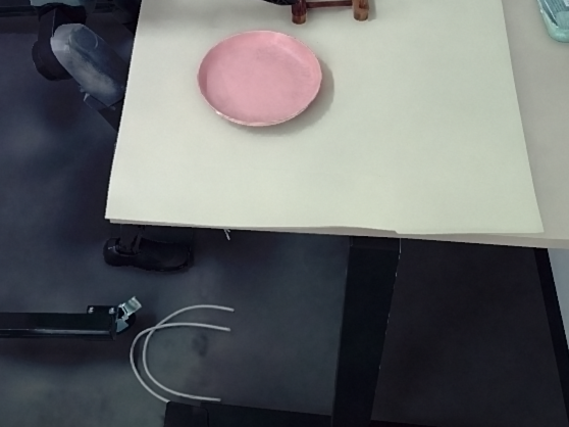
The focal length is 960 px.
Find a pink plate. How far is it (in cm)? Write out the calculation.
Position in the image: (229, 75)
Opposite edges: (196, 78), (322, 78)
Apparent size = 322 - 196 = 126 px
Real size ≈ 19.2 cm
Depth = focal length * real size / apparent size = 960 * 19.2 / 126 = 146.3 cm
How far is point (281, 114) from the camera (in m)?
1.456
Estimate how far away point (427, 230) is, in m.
1.312
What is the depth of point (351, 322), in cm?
150.2
